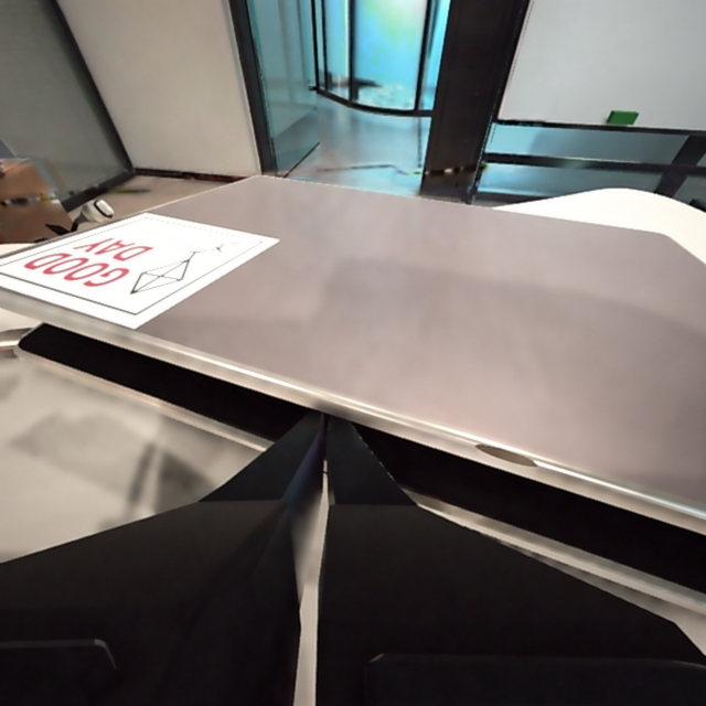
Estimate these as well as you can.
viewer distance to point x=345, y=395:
0.08 meters
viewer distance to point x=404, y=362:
0.10 meters
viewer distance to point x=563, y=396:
0.09 meters
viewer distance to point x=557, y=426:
0.08 meters
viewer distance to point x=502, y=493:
0.10 meters
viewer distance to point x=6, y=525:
0.11 meters
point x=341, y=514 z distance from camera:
0.05 meters
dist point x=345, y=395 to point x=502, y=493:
0.07 meters
